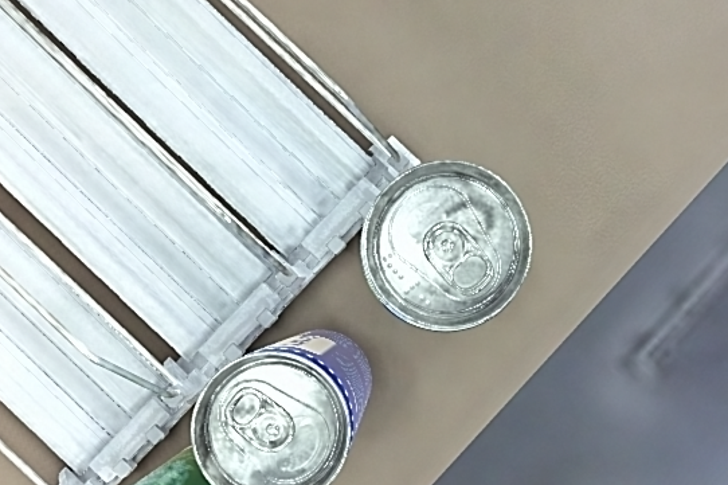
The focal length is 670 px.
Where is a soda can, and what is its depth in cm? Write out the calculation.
Pixel: (442, 251)
Endpoints: (385, 306), (507, 184)
Apparent size = √((507 − 385)² + (306 − 184)²) = 173 px
Real size ≈ 5.5 cm
Depth = focal length × real size / apparent size = 670 × 5.5 / 173 = 21.3 cm
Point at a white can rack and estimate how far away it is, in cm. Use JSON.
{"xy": [179, 87], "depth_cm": 33.7}
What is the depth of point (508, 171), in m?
0.35
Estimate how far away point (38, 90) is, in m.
0.34
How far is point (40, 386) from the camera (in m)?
0.34
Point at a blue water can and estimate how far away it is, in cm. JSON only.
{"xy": [259, 437], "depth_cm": 21.9}
